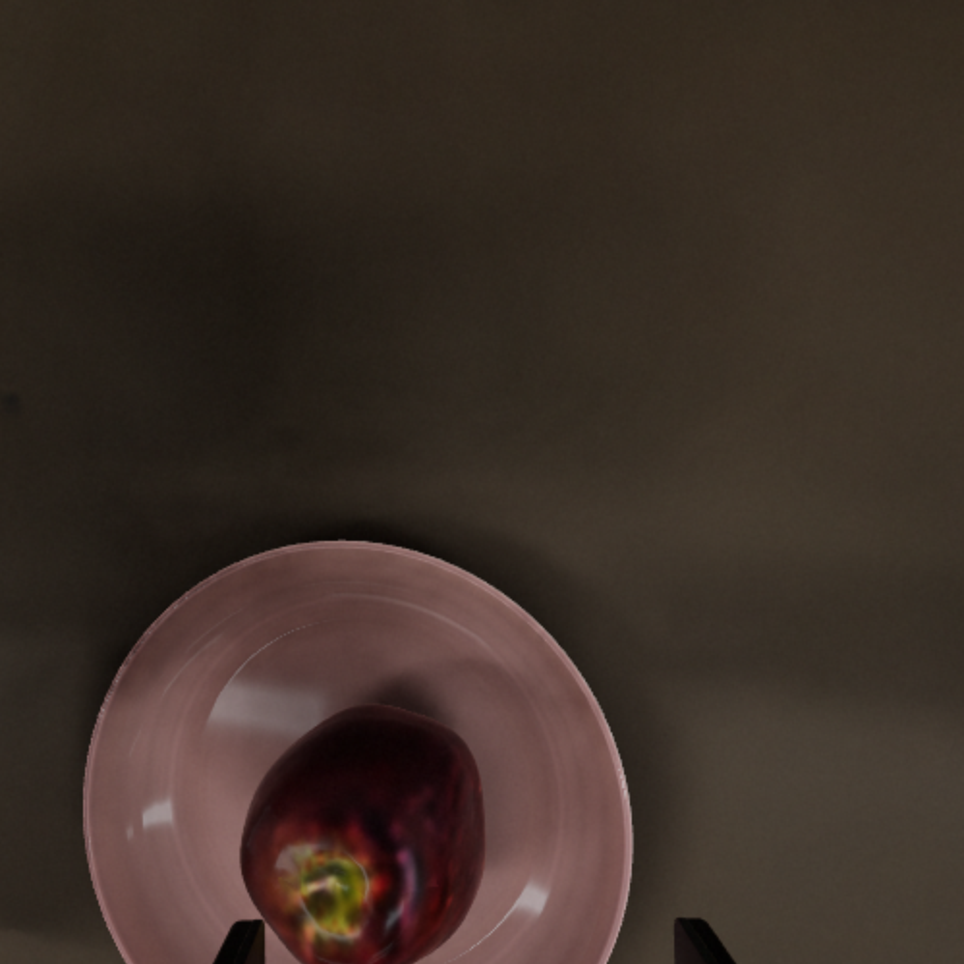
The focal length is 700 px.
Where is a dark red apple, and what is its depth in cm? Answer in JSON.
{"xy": [362, 891], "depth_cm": 18.5}
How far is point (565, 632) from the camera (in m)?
0.26
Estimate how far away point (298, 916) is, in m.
0.19
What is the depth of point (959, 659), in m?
0.24
